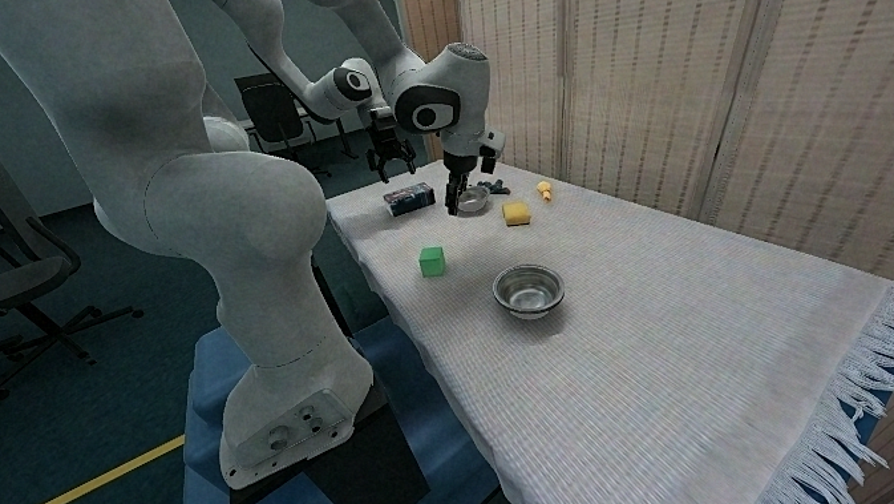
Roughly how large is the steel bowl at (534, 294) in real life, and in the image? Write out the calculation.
Real size: about 13.1 cm
Opposite edges: (493, 287), (564, 287)
Size in pixels = 564 - 493 = 71 px
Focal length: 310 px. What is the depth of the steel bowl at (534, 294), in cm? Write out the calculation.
Distance = focal length * real size / size in pixels = 310 * 13.1 / 71 = 57.2 cm
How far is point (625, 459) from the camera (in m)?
0.38
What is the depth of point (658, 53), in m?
0.84
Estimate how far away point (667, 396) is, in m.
0.43
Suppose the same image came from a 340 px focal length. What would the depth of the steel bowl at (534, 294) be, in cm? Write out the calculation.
Distance = focal length * real size / size in pixels = 340 * 13.1 / 71 = 62.7 cm
